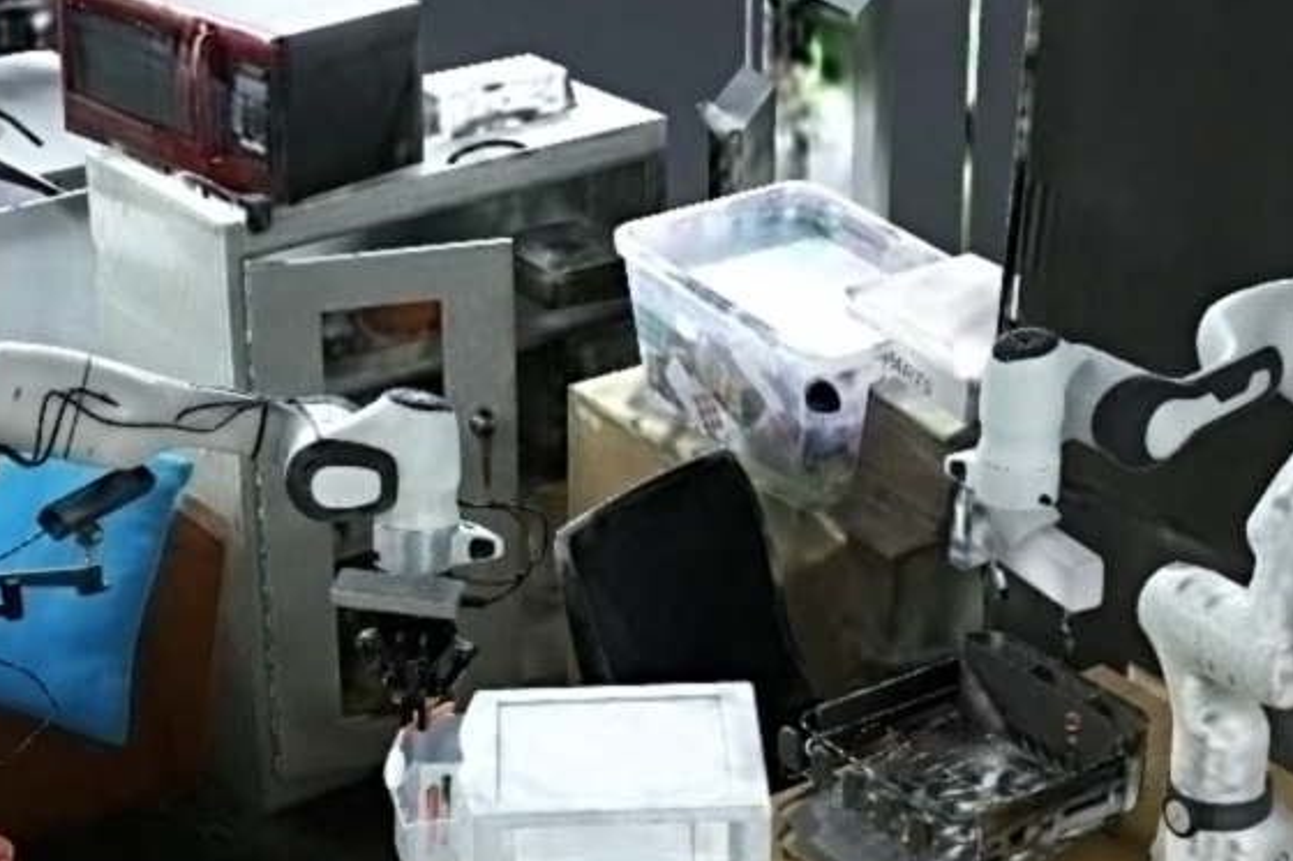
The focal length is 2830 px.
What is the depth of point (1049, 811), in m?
3.38
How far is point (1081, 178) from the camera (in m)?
3.76
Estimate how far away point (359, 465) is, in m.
2.83
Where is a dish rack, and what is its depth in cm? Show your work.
Location: (961, 802)
Opposite edges: (780, 847), (1126, 700)
Apparent size = √((1126 − 780)² + (847 − 700)²) = 376 px
Actual size ≈ 46.6 cm
Distance = focal length × actual size ÷ apparent size = 2830 × 46.6 ÷ 376 = 350.7 cm
